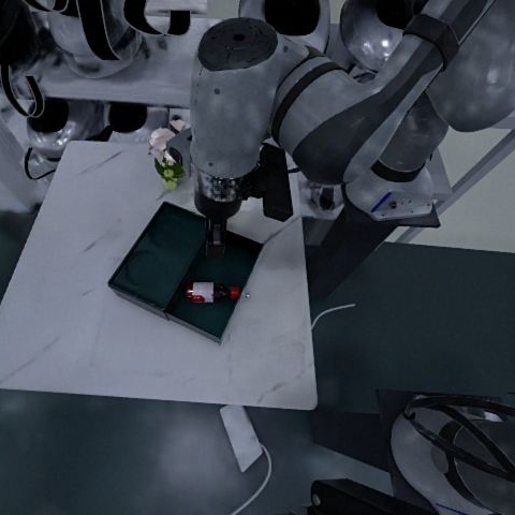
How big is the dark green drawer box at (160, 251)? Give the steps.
Actual size ≈ 25.3 cm
Edges: (137, 305), (181, 207)
Apparent size = sqrt((181 - 137)^2 + (305 - 207)^2) = 107 px
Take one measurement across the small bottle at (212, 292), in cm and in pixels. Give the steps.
Actual size ≈ 9.5 cm
Edges: (186, 292), (230, 292)
Apparent size = 230 - 186 = 44 px
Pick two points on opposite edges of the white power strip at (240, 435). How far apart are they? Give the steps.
Actual size ≈ 10.0 cm
Edges: (229, 440), (254, 431)
Apparent size = sqrt((254 - 229)^2 + (440 - 431)^2) = 27 px
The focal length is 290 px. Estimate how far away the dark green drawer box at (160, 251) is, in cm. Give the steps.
Depth = focal length * actual size / apparent size = 290 * 25.3 / 107 = 68.6 cm
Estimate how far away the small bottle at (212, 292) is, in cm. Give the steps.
Depth = focal length * actual size / apparent size = 290 * 9.5 / 44 = 62.6 cm
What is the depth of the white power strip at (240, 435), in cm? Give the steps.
Depth = focal length * actual size / apparent size = 290 * 10.0 / 27 = 107.4 cm
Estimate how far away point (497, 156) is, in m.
1.151
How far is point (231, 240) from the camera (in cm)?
71.9
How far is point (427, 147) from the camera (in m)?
0.595
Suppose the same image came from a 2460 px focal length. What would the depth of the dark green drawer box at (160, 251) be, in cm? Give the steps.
Depth = focal length * actual size / apparent size = 2460 * 25.3 / 107 = 581.7 cm
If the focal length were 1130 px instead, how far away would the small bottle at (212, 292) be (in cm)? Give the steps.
Depth = focal length * actual size / apparent size = 1130 * 9.5 / 44 = 244.0 cm
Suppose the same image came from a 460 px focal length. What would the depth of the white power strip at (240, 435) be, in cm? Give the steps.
Depth = focal length * actual size / apparent size = 460 * 10.0 / 27 = 170.4 cm
